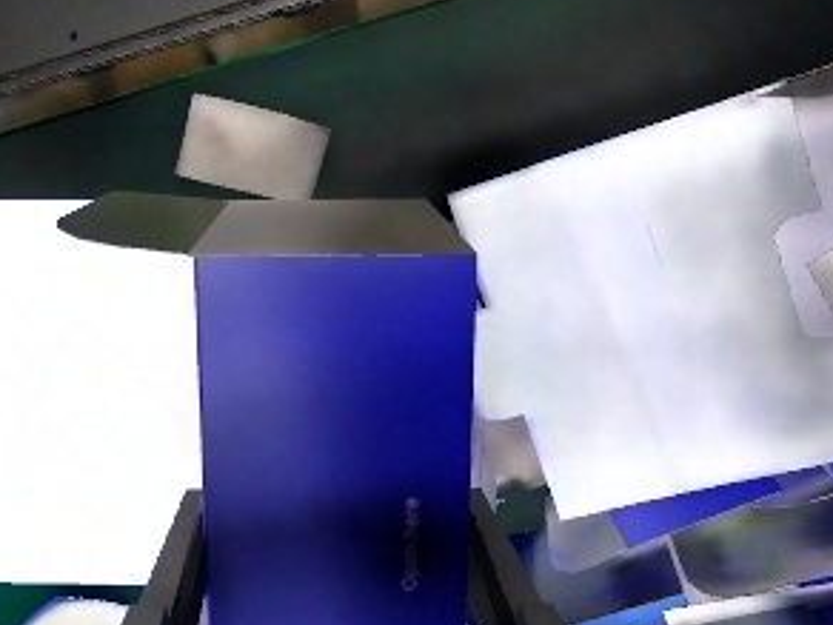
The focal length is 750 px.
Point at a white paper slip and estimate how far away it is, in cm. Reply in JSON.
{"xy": [258, 138], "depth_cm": 35.2}
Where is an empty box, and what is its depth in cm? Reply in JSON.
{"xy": [688, 372], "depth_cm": 25.2}
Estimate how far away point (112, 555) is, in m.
0.238
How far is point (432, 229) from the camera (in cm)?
16.9
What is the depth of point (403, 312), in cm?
14.7
